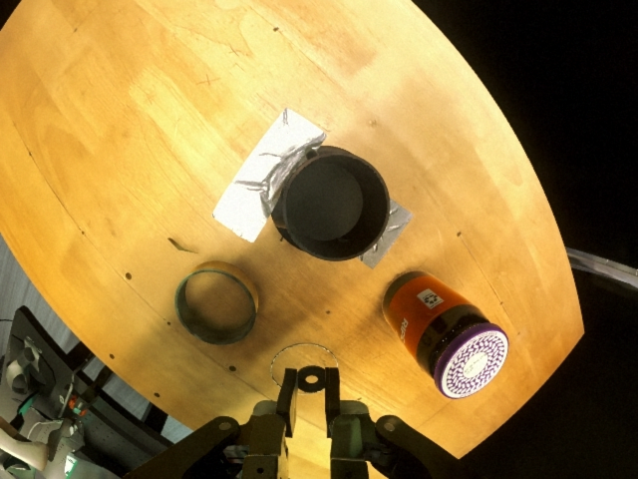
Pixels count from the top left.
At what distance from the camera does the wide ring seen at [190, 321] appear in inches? 10.2 inches
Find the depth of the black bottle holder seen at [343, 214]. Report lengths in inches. 10.4 inches
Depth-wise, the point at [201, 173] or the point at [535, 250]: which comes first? the point at [201, 173]
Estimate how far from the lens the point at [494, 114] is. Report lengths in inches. 10.3 inches
